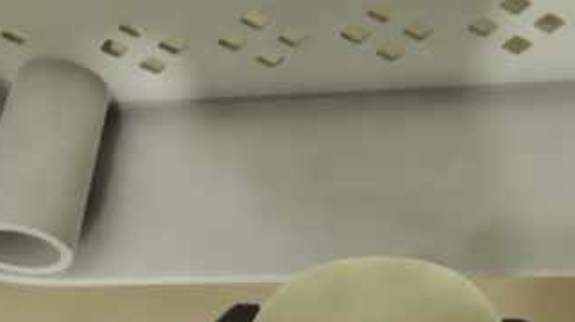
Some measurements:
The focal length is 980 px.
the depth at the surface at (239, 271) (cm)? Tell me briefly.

From where the picture was taken, the surface at (239, 271) is about 18.1 cm away.

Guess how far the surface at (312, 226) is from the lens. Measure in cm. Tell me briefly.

The z-distance from the camera to the surface at (312, 226) is 18.2 cm.

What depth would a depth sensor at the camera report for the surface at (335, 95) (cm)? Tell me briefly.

From the lens, the surface at (335, 95) is about 19.2 cm away.

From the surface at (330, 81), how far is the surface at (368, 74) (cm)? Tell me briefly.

The surface at (330, 81) and the surface at (368, 74) sit about 0.8 cm from each other.

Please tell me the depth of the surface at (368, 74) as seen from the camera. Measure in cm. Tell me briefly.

The estimated depth of the surface at (368, 74) from the camera is 18.6 cm.

